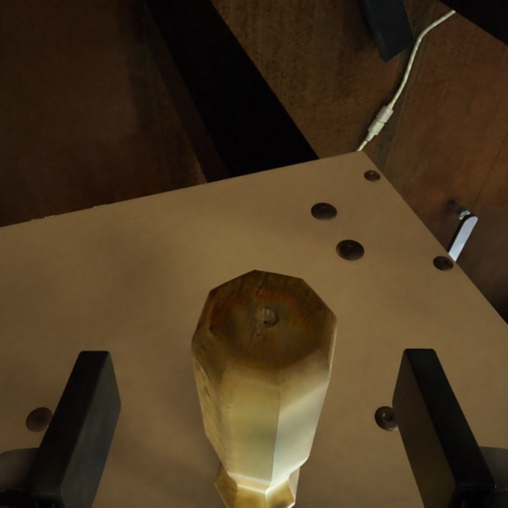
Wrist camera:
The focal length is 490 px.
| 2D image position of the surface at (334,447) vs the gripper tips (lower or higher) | Lower. |
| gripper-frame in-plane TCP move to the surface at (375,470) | Right by 6.3 centimeters and down by 14.0 centimeters. |
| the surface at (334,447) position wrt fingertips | Right by 4.3 centimeters, down by 13.7 centimeters and forward by 7.4 centimeters. |
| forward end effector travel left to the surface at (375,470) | 6.3 centimeters. |
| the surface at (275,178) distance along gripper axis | 29.5 centimeters. |
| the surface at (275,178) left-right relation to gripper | Right. |
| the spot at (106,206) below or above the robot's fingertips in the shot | Above. |
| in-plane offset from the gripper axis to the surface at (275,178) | Right by 1.8 centimeters and down by 7.0 centimeters. |
